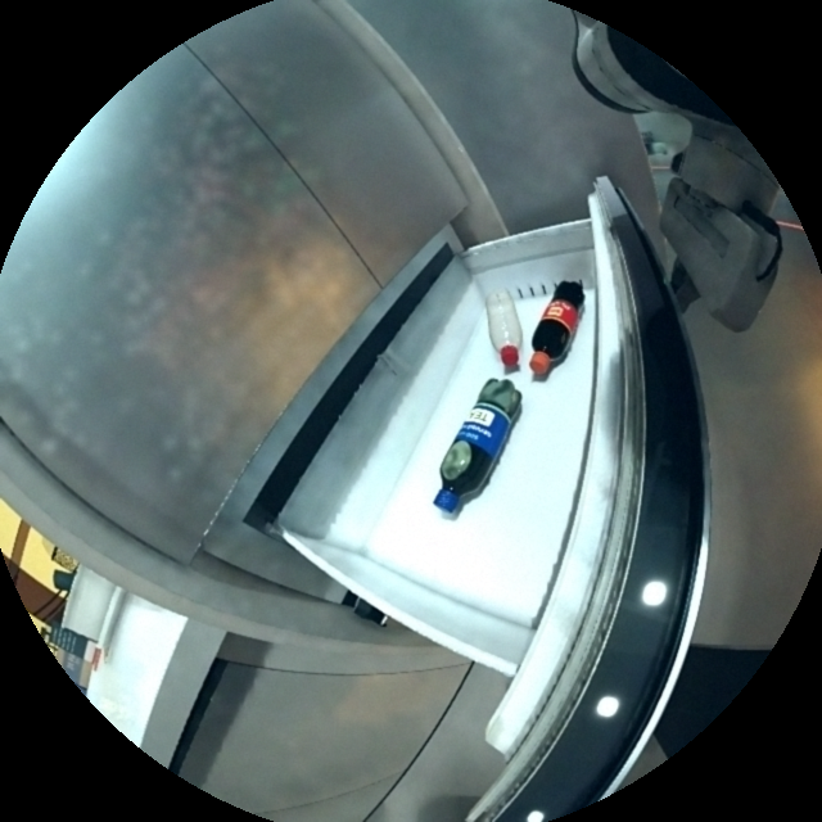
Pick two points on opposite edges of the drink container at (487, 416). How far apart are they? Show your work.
Physical size ≈ 6.0 cm
Edge pixels: (461, 427), (500, 447)
Size in the image = √((500 - 461)² + (447 - 427)²) = 44 px
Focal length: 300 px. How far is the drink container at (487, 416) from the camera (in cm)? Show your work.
Depth = focal length × physical size / size in the image = 300 × 6.0 / 44 = 40.9 cm
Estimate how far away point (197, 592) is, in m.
0.176
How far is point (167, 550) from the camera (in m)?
0.189
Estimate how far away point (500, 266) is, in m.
0.602
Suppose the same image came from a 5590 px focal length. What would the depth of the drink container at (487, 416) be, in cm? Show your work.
Depth = focal length × physical size / size in the image = 5590 × 6.0 / 44 = 762.3 cm
